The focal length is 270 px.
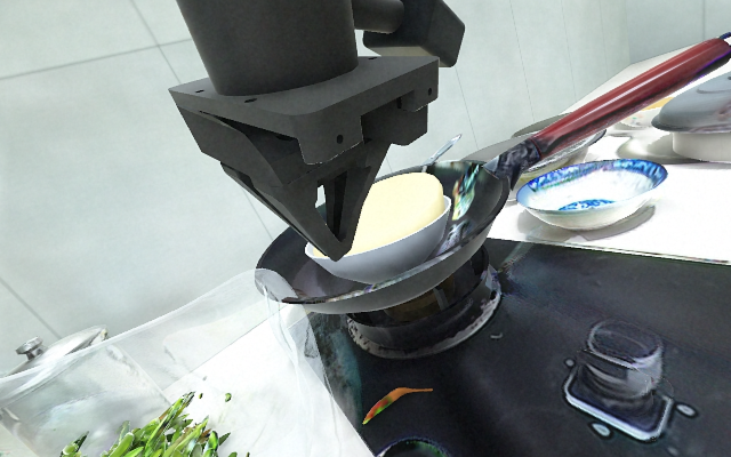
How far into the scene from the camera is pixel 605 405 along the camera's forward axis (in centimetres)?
18.2

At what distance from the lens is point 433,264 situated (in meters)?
0.205

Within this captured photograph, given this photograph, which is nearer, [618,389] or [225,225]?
[618,389]

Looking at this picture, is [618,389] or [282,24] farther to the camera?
[618,389]

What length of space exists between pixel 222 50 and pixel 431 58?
0.068 metres

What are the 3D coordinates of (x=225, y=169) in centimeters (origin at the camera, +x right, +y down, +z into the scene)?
(-6.2, -2.6, 12.2)

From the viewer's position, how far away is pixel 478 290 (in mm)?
295

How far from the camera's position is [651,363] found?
0.200 metres

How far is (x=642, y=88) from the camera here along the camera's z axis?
248mm

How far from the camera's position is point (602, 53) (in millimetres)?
1109

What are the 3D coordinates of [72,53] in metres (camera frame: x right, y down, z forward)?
(-0.376, -0.225, 0.352)

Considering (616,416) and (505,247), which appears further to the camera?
(505,247)

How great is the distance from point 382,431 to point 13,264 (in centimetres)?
48.1

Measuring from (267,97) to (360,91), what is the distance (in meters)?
0.030

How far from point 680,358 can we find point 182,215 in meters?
0.570

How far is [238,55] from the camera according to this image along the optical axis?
0.269ft

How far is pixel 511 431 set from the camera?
19.8 cm

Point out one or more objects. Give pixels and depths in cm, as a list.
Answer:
- metal wok lid (685, 109): 37.8 cm
- small curved chili (372, 413): 24.8 cm
- black wok (411, 247): 28.0 cm
